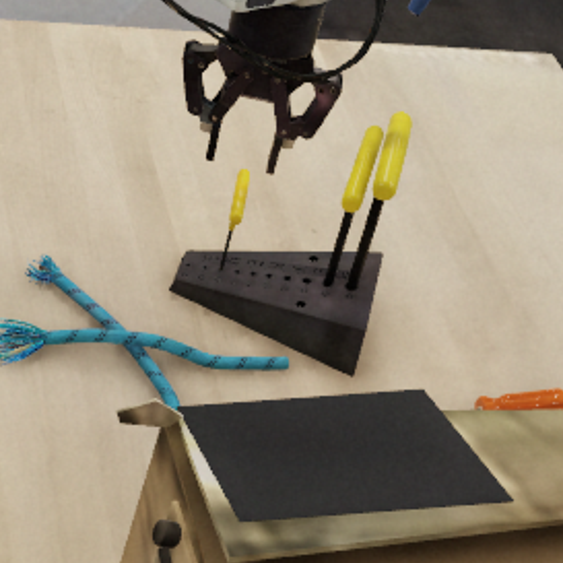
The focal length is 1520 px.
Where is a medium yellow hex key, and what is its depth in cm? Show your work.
Pixel: (351, 199)
Opposite edges: (323, 285), (377, 125)
Apparent span = √((377 - 323)² + (285 - 125)²) = 169 px
Real span ≈ 16.1 cm
Distance = focal length × real span / apparent span = 1520 × 16.1 / 169 = 144.8 cm
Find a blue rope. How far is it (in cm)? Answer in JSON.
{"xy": [23, 339], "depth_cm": 137.1}
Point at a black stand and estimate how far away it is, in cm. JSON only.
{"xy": [267, 279], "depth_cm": 147.5}
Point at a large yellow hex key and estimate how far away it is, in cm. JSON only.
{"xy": [401, 118], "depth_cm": 138.6}
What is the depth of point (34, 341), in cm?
137.2
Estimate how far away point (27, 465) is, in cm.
128.1
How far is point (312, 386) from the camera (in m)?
1.418
